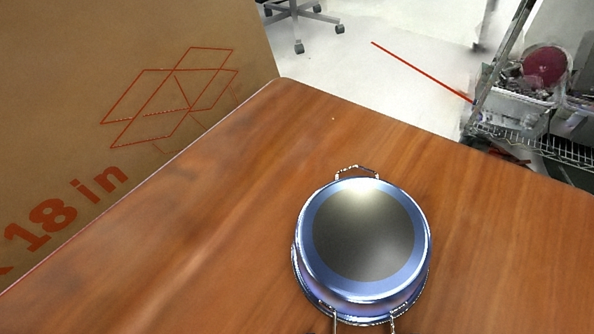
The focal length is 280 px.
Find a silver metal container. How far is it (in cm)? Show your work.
Position in the image: (387, 266)
Endpoints: (293, 238), (420, 295)
Apparent size = √((420 - 293)² + (295 - 238)²) = 139 px
Real size ≈ 9.0 cm
Distance from the camera = focal length × real size / apparent size = 280 × 9.0 / 139 = 18.1 cm
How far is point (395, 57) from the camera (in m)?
1.762
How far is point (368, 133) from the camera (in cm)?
28.2
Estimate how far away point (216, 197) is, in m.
0.234
